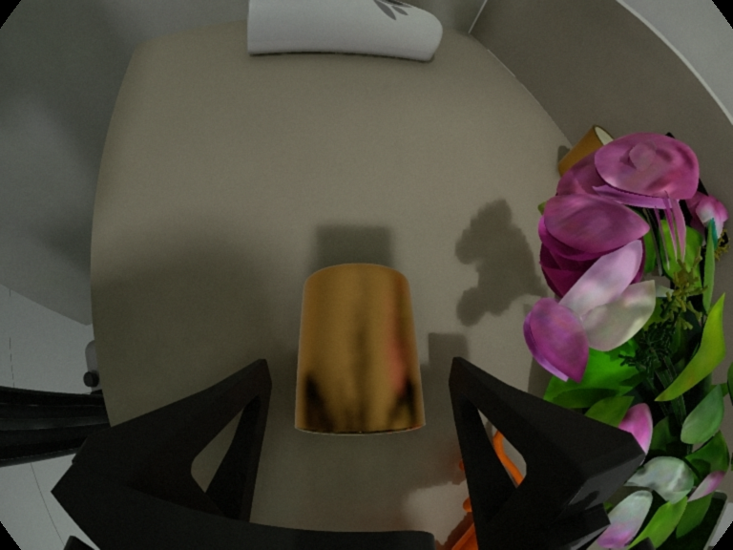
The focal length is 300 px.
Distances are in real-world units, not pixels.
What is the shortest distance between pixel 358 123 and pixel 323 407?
19.4 cm

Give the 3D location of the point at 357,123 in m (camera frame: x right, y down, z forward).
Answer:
(-0.007, -0.113, 0.208)

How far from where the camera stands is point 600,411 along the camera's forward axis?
10.4cm

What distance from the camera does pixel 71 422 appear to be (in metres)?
0.268

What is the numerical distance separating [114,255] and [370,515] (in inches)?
7.78

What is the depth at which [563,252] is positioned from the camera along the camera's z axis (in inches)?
3.08

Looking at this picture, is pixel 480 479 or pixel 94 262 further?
pixel 94 262

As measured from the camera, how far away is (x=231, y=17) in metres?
0.237

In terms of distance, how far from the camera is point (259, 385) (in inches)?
3.92

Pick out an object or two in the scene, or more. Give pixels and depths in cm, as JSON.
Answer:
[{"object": "gold candle", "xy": [381, 359], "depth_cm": 10.0}, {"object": "pink flowers", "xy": [656, 393], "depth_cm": 13.3}]

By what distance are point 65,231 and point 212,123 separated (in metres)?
0.513

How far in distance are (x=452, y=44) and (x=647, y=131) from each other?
0.884 feet

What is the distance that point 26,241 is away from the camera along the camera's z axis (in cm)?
32.2

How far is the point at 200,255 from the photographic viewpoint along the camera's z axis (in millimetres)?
147

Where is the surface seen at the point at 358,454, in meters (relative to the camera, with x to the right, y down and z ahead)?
(-0.004, 0.087, 0.130)

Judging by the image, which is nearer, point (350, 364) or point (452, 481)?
point (350, 364)

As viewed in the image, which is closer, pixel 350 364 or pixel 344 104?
pixel 350 364

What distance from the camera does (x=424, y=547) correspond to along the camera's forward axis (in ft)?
0.097
